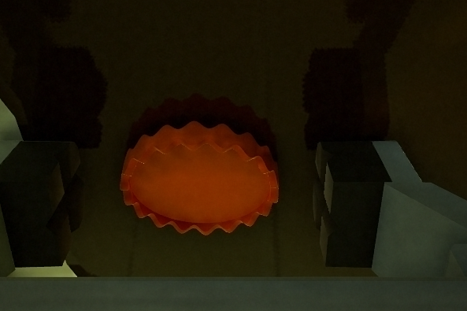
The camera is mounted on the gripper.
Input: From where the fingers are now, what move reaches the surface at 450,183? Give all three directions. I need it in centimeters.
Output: 5.4 centimeters right / 0.7 centimeters down / 0.6 centimeters forward.
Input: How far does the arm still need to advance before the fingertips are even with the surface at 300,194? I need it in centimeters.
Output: 0.8 centimeters.
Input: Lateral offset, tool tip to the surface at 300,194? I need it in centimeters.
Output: 2.2 centimeters right.
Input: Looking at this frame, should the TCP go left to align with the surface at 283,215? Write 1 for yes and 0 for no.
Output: 0
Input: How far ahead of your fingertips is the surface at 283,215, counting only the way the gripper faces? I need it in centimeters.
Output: 1.1 centimeters.
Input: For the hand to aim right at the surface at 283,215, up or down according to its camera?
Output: Down.
